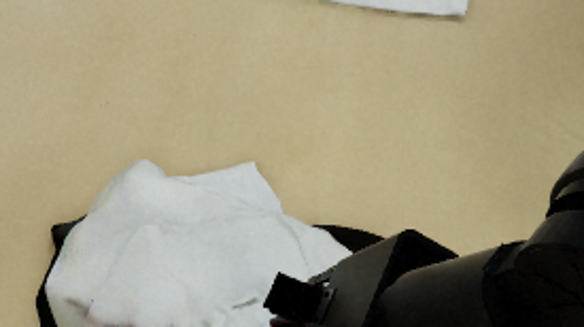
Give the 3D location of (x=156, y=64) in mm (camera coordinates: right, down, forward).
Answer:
(-171, -124, 843)

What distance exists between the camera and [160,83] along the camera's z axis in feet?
2.732

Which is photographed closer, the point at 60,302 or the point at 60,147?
the point at 60,302

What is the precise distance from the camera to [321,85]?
854 mm

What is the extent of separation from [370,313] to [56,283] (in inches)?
15.42

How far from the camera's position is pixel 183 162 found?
793 millimetres

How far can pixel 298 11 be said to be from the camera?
35.23 inches

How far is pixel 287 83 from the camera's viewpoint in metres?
0.850

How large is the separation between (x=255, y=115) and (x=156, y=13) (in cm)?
19.4

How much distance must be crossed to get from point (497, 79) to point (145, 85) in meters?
0.435

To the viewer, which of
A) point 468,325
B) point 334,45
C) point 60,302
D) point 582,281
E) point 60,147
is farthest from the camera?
point 334,45

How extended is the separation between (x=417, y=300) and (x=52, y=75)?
63.3 centimetres

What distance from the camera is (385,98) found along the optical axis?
85.5 cm

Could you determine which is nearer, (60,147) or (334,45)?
(60,147)

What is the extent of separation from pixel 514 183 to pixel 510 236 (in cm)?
6.6

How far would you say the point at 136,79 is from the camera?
832 millimetres

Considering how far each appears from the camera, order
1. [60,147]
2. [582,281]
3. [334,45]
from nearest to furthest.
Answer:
[582,281]
[60,147]
[334,45]

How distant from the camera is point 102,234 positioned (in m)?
0.679

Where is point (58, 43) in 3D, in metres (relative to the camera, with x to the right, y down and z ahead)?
(-0.296, -0.153, 0.842)

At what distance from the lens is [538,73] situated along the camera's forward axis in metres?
0.891

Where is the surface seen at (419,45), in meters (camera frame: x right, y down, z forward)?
(0.157, -0.147, 0.891)

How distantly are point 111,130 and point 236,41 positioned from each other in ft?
0.647
